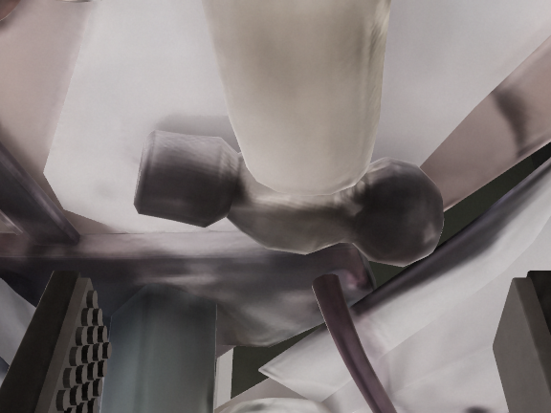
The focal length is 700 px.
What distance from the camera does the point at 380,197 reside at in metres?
0.188

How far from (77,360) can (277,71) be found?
0.221 feet

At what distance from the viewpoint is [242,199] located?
0.629 feet

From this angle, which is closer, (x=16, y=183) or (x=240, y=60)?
(x=240, y=60)

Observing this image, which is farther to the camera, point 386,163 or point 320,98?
point 386,163

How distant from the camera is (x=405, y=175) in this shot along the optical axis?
0.193 meters

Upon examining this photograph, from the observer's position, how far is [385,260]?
19.5cm

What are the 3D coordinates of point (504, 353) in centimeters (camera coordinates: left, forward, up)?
(-4.1, 12.6, -2.7)

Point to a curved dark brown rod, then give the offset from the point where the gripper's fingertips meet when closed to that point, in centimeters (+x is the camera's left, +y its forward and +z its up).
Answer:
(321, 287), offset (-1.0, 9.0, -1.5)

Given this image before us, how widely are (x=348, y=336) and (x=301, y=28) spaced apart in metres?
0.118

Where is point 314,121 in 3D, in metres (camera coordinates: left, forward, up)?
(-0.008, 0.152, 0.018)

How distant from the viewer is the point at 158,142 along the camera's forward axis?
0.193m

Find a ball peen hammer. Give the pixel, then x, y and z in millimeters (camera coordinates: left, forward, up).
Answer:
[297, 97], at (-5, 146, 23)

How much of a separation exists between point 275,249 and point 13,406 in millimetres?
110

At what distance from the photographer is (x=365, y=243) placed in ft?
0.631

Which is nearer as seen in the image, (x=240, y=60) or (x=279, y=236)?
(x=240, y=60)

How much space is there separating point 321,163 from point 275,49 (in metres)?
0.035

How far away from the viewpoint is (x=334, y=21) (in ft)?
0.430

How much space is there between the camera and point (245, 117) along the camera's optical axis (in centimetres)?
15.8
